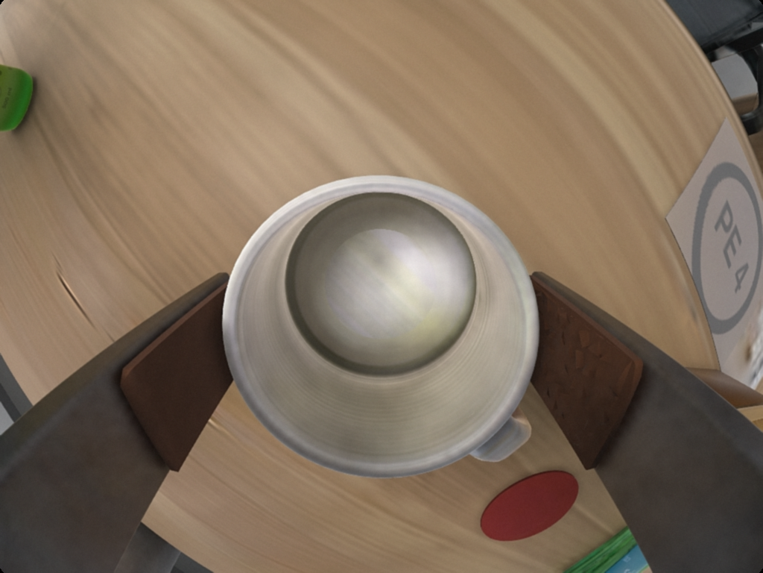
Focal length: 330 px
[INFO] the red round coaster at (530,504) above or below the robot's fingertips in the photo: below
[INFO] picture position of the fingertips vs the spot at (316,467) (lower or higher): higher
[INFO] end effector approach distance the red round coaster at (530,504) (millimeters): 58
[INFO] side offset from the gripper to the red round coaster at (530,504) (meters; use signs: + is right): +0.126
